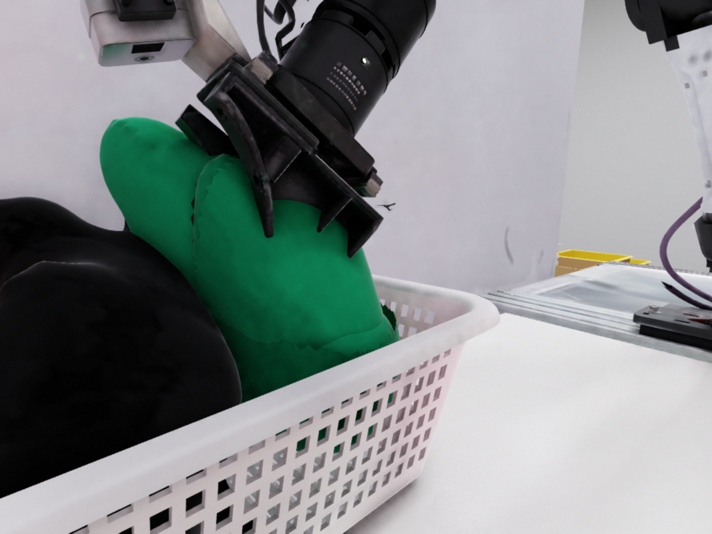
Which of these is closer to the viewer: the white laundry basket at pixel (450, 324) or point (688, 38)?
the white laundry basket at pixel (450, 324)

Which of these is closer to the viewer: point (370, 69) or point (241, 457)?
point (241, 457)

Which of these is closer to the viewer: point (664, 47) or point (488, 55)?
point (664, 47)

Which of these is closer to the viewer: point (547, 70) or point (387, 518)?
point (387, 518)

What is the true 3D distance from the white laundry basket at pixel (450, 324) to point (547, 70)?
718 mm

Distance, point (664, 47) to point (488, 55)?
278 mm

